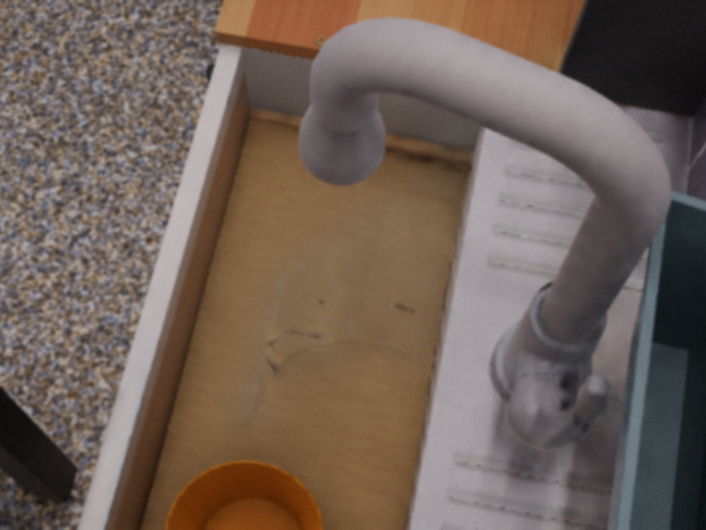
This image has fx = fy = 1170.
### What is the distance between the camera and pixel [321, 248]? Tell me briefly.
0.724 m, roughly.

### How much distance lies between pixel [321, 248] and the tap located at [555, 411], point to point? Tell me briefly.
Approximately 0.240 m.

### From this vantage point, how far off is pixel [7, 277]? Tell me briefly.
Its depth is about 1.183 m.

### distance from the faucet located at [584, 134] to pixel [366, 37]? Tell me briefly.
Roughly 0.080 m.

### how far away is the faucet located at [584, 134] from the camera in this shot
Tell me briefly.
That's 0.373 m.

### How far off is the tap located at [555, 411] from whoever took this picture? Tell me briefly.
It's roughly 0.525 m from the lens.

